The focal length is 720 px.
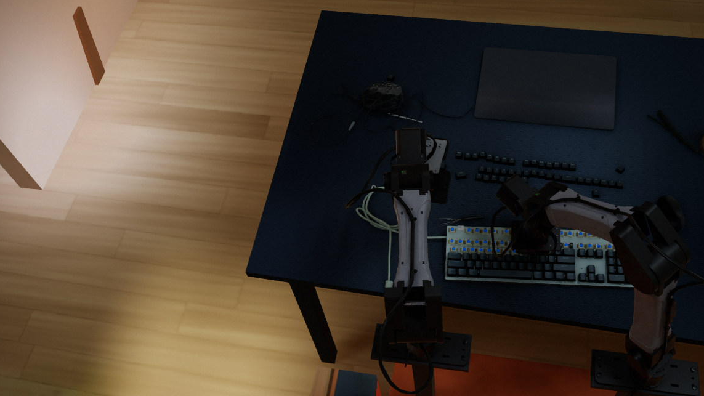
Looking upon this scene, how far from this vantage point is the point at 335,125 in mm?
1926

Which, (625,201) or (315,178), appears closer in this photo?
(625,201)

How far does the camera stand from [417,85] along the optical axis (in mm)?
1970

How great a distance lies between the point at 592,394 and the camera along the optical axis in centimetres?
180.4

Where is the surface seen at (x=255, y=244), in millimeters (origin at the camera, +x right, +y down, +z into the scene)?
(-234, 112, 1748)

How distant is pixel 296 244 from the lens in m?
1.734

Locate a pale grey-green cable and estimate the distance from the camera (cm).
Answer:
(388, 282), 162.0 cm

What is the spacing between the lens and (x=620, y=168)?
5.696ft

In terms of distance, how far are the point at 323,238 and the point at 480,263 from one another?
38.3 cm

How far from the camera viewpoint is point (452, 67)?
199.4 centimetres

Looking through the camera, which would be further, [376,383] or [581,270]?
[376,383]

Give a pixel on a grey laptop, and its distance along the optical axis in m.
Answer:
(506, 98), 1.894 m

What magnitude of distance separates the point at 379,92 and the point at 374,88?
0.079ft

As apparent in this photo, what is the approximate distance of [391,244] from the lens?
170.3 cm

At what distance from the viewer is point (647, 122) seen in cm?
181.3

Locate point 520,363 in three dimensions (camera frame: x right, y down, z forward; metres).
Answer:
(0.440, 0.432, 1.870)

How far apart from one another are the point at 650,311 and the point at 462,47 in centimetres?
102.2

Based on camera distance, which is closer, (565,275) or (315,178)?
(565,275)

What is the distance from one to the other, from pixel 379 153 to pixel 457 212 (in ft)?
0.876
